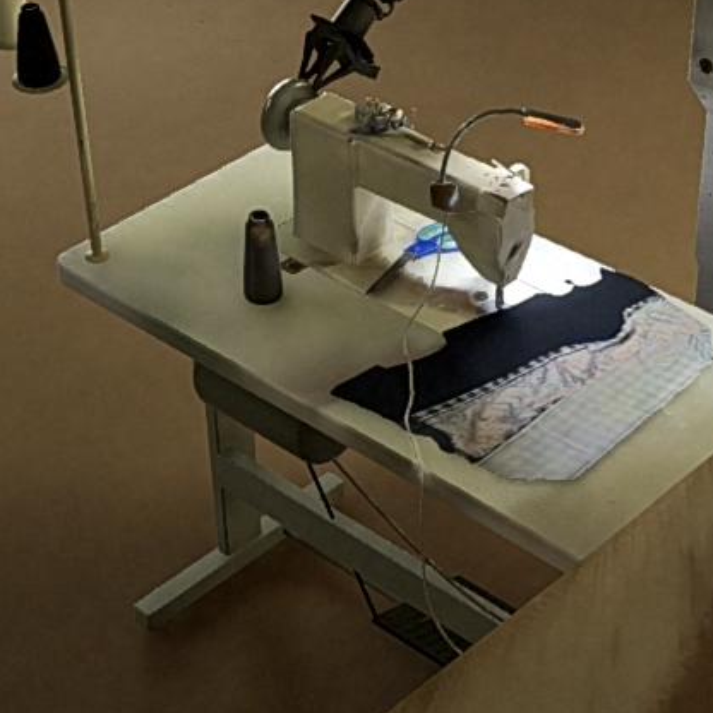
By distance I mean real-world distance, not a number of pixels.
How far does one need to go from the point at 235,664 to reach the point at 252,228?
2.977 ft

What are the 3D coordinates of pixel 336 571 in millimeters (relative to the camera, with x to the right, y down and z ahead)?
(-37, 402, 3563)

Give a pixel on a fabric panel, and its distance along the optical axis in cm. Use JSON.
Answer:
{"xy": [504, 376], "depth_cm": 273.5}

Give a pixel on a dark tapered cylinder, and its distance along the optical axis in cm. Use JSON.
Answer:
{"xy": [257, 240], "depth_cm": 284.7}

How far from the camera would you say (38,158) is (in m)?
4.841

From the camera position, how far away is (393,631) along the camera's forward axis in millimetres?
3295

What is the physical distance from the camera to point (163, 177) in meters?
4.748

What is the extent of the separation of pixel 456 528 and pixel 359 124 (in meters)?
1.044

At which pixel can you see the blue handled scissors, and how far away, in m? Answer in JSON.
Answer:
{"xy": [403, 259], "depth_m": 2.972}

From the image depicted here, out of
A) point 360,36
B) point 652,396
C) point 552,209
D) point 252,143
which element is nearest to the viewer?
point 652,396

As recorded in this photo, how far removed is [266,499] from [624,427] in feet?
2.926

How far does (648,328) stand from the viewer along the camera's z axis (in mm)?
2820

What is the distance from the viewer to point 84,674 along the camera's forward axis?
11.029 feet

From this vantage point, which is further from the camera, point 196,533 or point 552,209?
point 552,209

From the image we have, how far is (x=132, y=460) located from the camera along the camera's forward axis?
3.847 meters

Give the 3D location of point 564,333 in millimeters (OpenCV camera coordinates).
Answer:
(306, -34, 2814)

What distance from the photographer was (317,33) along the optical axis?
9.835ft

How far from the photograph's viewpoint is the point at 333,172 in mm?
2916

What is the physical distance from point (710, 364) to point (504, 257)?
1.084 ft

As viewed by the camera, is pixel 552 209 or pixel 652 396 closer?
pixel 652 396
